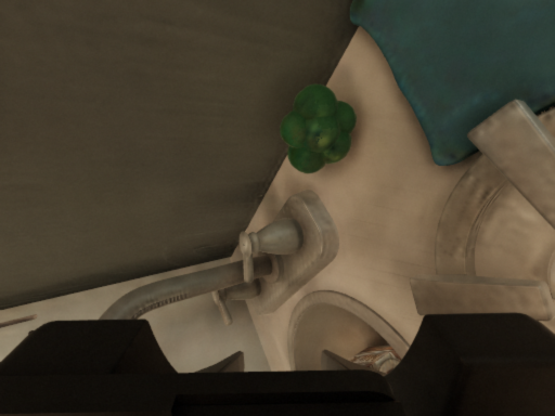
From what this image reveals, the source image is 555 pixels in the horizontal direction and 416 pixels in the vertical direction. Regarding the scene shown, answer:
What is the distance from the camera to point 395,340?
0.165 meters

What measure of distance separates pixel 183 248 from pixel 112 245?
7.5 cm

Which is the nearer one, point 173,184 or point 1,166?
point 1,166

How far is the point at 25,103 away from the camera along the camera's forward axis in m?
0.128

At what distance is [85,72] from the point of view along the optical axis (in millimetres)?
128

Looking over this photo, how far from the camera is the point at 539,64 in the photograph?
9.5 cm

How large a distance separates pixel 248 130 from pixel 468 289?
6.30 inches

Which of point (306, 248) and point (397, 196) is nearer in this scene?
point (397, 196)

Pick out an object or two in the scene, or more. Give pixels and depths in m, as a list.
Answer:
- spout (133, 306): 0.180 m
- tap handle (281, 231): 0.201 m

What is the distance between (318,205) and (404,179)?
69mm

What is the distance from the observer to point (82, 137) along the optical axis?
0.502 feet

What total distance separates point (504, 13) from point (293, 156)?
0.110m

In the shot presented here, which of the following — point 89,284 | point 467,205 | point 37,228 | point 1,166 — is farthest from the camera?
point 89,284

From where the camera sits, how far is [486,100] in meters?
0.110

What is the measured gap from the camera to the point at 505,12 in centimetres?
10.1

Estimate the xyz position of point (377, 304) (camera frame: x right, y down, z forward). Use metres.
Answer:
(0.064, 0.062, 0.176)

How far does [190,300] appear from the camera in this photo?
32.1cm

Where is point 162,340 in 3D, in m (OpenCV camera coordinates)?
(-0.120, 0.138, 0.286)
